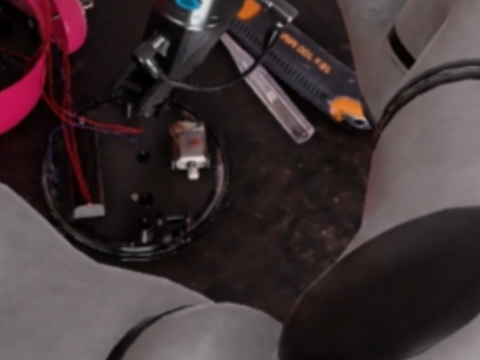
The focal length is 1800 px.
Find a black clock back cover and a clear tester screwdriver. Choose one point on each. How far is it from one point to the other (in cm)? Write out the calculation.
Black clock back cover: at (170, 176), depth: about 112.2 cm
Clear tester screwdriver: at (293, 118), depth: about 114.6 cm
Difference in the image plane: about 8.3 cm
Depth difference = 114.6 - 112.2 = 2.4 cm
Straight-line distance = sqrt(difference in the image plane^2 + depth difference^2) = sqrt(8.3^2 + 2.4^2) = 8.6 cm
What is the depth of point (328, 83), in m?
1.151
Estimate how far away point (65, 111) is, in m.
1.094
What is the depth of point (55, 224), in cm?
109.5
